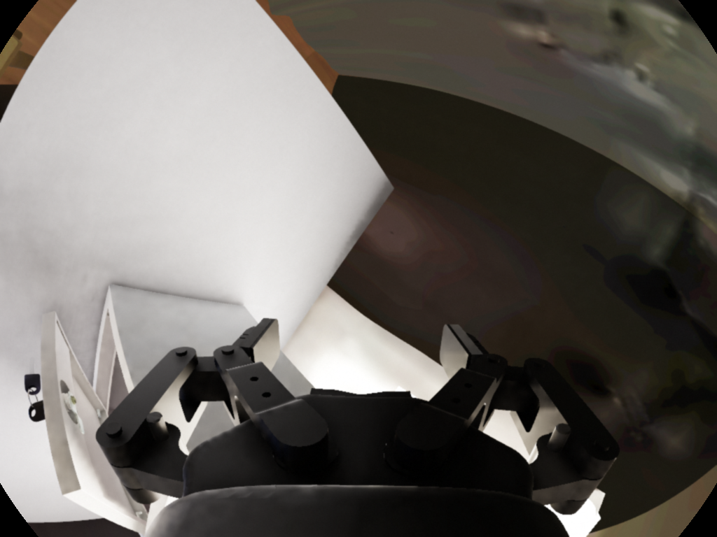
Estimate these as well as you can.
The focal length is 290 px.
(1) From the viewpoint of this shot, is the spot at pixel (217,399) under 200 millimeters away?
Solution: Yes.
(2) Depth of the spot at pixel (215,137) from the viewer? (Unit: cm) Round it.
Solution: Around 28 centimeters.
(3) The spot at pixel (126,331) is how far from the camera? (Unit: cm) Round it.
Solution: Around 22 centimeters.
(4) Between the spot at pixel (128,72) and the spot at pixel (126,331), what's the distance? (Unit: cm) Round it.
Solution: Around 26 centimeters.
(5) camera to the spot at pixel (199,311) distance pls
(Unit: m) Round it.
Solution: Around 0.35 meters.
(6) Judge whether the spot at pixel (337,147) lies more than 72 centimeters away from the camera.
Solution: No.
